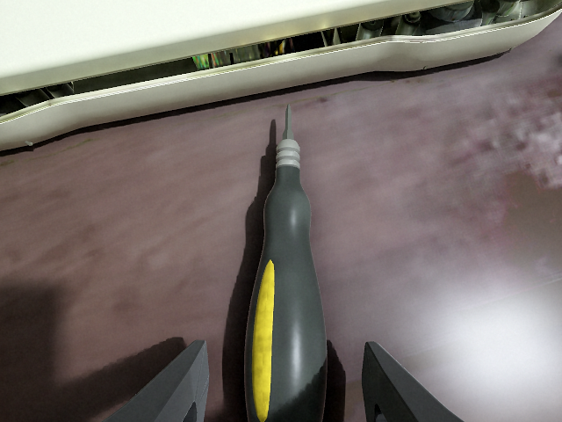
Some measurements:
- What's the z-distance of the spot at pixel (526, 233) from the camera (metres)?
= 0.129
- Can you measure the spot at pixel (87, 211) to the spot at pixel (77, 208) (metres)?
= 0.004
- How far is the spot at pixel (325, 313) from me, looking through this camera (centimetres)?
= 12.2
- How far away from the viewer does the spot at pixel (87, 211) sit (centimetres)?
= 13.4
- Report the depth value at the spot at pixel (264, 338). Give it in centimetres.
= 9.9
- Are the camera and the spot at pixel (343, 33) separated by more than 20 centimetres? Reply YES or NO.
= NO
